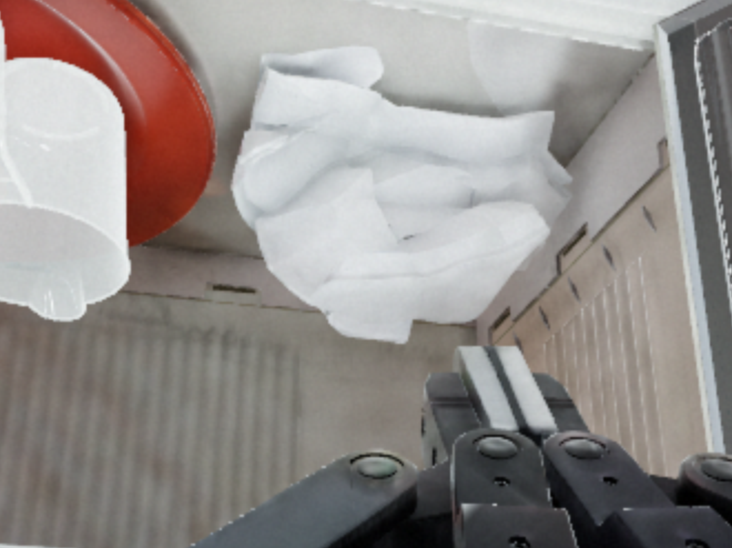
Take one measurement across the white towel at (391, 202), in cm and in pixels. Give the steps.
True span ≈ 13.6 cm
Endpoints: (239, 149), (536, 254)
Apparent span = √((536 - 239)² + (254 - 149)²) = 315 px
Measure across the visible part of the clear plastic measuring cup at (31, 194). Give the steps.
True span ≈ 10.9 cm
Endpoints: (23, 305), (41, 58)
Apparent span = √((41 - 23)² + (305 - 58)²) = 248 px
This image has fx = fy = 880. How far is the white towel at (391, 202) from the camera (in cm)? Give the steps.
Depth = focal length × true span / apparent span = 880 × 13.6 / 315 = 38.0 cm
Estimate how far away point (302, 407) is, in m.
0.542
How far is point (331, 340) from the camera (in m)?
0.559
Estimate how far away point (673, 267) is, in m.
0.366
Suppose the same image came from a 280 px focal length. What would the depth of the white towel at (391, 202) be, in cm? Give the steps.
Depth = focal length × true span / apparent span = 280 × 13.6 / 315 = 12.1 cm
